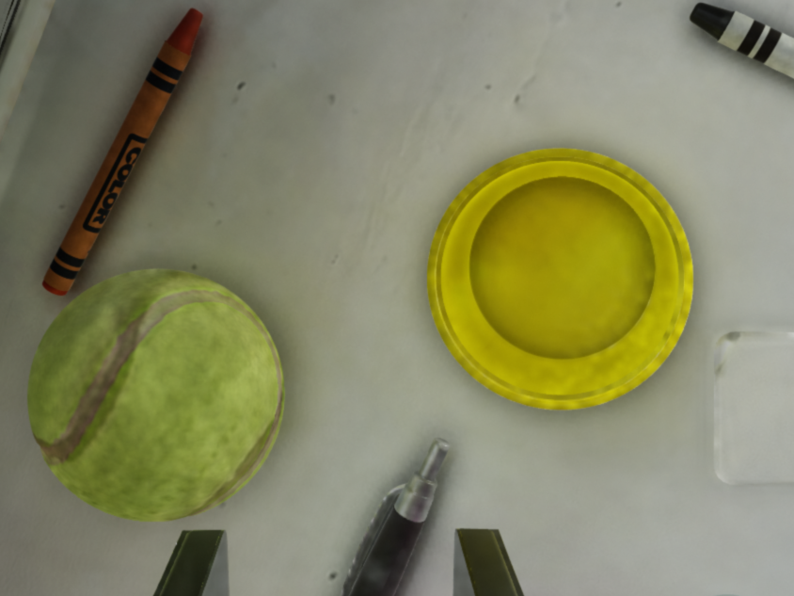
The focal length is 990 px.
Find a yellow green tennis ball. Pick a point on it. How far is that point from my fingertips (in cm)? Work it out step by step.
Where the fingertips would meet: at (343, 580), depth ≈ 17.1 cm
Yellow green tennis ball: at (189, 355), depth ≈ 22.5 cm
Forward = object depth - fingertip depth = 22.5 - 17.1 = 5.4 cm
Right of the fingertips ≈ -3.6 cm
Down from the fingertips ≈ -3.7 cm
Total distance = √(forward² + right² + down²) = √(5.4² + (-3.6)² + (-3.7)²) = 7.5 cm
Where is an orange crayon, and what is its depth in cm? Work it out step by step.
Location: (125, 152)
Opposite edges: (50, 292), (197, 10)
Apparent size = √((197 - 50)² + (292 - 10)²) = 318 px
Actual size ≈ 8.9 cm
Distance from the camera = focal length × actual size / apparent size = 990 × 8.9 / 318 = 27.7 cm
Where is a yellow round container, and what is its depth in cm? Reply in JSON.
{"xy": [608, 307], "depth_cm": 25.0}
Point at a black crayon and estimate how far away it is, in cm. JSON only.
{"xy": [786, 59], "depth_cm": 22.9}
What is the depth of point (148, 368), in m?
0.222
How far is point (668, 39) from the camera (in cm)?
24.1
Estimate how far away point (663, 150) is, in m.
0.246
